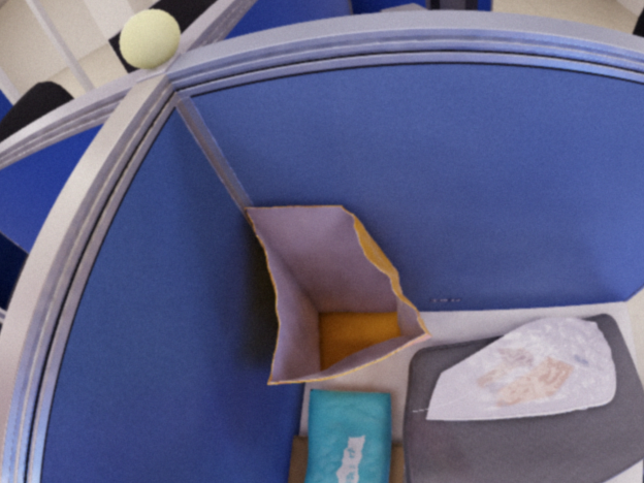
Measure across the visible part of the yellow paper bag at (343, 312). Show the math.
Physical span ≈ 15.3 cm
Endpoints: (329, 205), (351, 371)
Apparent span = √((351 - 329)² + (371 - 205)²) = 167 px
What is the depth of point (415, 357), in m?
0.428
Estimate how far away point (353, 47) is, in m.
0.177
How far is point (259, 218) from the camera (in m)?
0.333
